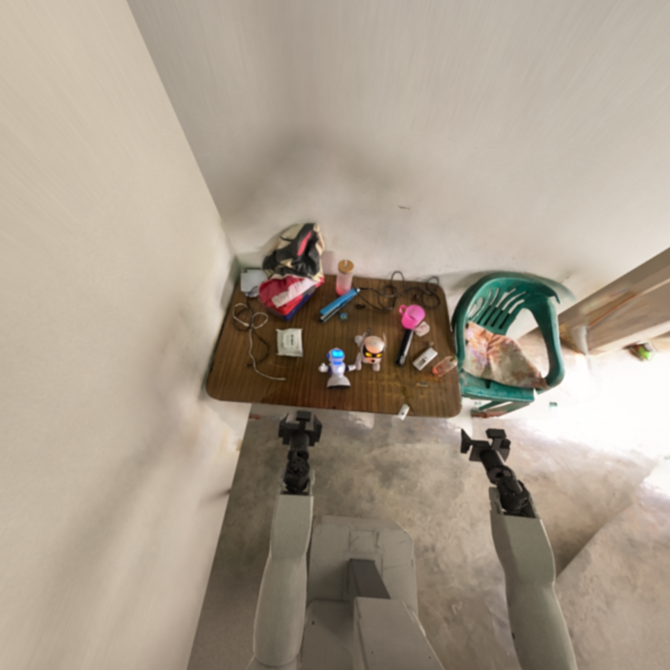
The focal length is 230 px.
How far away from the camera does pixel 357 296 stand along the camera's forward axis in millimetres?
1225

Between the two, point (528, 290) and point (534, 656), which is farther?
point (528, 290)

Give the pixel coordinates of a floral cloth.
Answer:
(509, 366)

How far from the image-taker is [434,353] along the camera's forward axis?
1.07m

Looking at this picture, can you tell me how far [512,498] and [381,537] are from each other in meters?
0.83

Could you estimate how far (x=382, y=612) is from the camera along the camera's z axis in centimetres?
68.5

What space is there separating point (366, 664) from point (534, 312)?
1445 millimetres

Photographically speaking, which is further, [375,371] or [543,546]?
[375,371]

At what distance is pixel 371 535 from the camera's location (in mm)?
1130

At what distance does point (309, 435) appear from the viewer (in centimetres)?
72.0

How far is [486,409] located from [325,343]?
131.0 centimetres

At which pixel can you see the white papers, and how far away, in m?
(250, 283), 1.187 m

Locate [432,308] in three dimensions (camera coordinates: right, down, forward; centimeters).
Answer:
(49.1, -13.5, 120.1)

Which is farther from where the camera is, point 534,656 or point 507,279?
point 507,279

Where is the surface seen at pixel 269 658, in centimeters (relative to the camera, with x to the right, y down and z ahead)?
(-12.8, 62.3, 43.3)

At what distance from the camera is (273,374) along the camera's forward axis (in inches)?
39.78

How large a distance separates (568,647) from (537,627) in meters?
0.06

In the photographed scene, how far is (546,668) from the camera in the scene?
44.7 centimetres

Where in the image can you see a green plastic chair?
[488,319]

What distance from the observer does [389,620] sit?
654 millimetres
